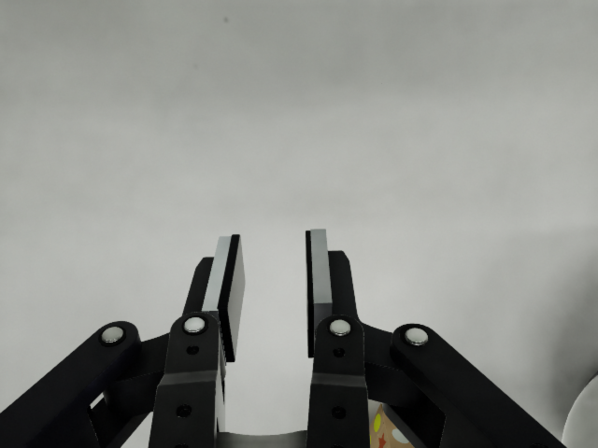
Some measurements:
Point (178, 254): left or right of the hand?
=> In this image, point (178, 254) sits on the gripper's left.
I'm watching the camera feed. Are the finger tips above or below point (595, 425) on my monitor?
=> In the picture, the finger tips are above point (595, 425).
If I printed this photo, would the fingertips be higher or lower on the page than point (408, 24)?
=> In the photo, the fingertips appear lower than point (408, 24).
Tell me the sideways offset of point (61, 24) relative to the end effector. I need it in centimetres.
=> The lateral shift required before the jaws line up with point (61, 24) is 11.2 cm to the left.
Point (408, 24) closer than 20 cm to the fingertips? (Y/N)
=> Y
